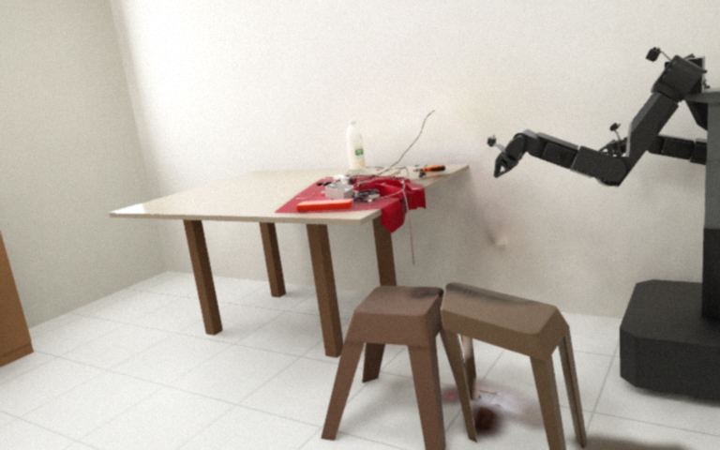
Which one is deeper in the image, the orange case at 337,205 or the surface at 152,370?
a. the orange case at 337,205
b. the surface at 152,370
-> b
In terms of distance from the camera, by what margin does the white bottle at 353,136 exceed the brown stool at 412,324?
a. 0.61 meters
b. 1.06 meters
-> b
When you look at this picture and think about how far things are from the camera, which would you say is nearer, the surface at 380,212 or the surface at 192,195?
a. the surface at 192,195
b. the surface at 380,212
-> b
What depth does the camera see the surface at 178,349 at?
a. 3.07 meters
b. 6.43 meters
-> a
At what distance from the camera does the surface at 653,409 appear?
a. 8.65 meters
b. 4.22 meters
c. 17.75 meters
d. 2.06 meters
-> d
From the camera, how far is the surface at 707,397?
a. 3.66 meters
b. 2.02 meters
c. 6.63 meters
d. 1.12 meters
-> b
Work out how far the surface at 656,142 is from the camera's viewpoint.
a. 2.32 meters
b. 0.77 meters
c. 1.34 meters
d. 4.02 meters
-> a
